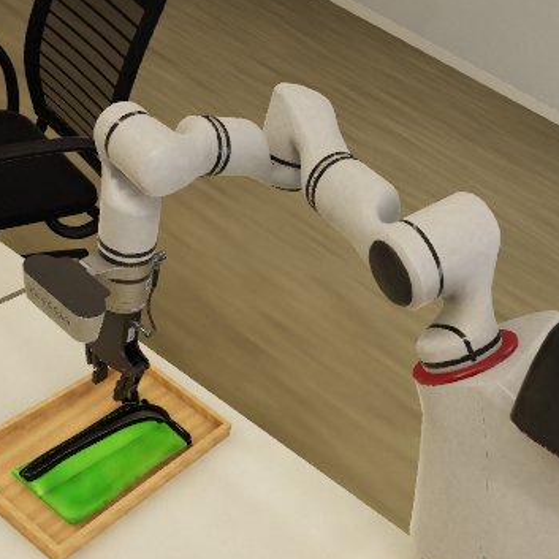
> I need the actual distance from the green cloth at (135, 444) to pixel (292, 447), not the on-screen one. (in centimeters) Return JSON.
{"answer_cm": 121.8}
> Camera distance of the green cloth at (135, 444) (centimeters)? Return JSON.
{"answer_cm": 99.4}
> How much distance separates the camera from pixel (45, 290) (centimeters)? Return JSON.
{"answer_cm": 74.9}
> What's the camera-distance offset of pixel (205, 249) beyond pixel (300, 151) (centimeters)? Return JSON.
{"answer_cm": 200.3}
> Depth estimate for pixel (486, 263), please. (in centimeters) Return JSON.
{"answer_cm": 69.6}
